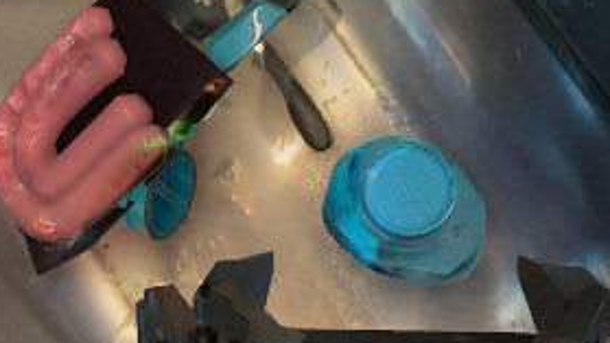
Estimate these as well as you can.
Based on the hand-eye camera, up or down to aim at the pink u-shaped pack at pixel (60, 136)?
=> Up
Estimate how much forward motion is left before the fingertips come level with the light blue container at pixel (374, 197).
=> Around 11.7 cm
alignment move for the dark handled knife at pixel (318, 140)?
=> 4.0 cm to the left, 1.3 cm up
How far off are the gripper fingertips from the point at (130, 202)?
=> Around 21.8 cm
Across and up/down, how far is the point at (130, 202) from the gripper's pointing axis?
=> 14.7 cm to the left, 1.6 cm down
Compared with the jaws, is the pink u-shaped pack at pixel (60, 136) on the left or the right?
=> Left
